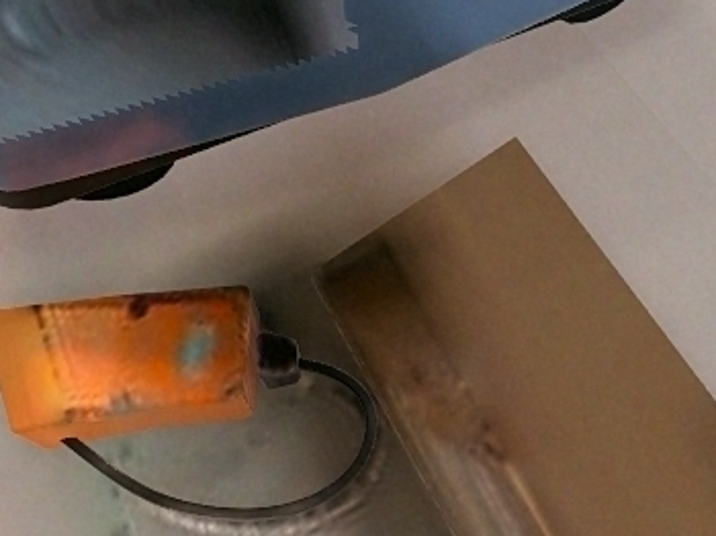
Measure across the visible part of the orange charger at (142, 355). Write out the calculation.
Physical size ≈ 10.4 cm
Opposite edges: (135, 292), (151, 429)
Size in pixels = √((151 − 135)² + (429 − 292)²) = 138 px
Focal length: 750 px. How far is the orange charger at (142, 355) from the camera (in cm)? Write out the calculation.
Depth = focal length × physical size ÷ size in pixels = 750 × 10.4 ÷ 138 = 56.5 cm
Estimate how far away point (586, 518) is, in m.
0.519
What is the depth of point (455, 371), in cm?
56.9
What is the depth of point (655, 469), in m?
0.531
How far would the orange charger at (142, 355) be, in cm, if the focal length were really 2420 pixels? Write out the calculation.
Depth = focal length × physical size ÷ size in pixels = 2420 × 10.4 ÷ 138 = 182.4 cm
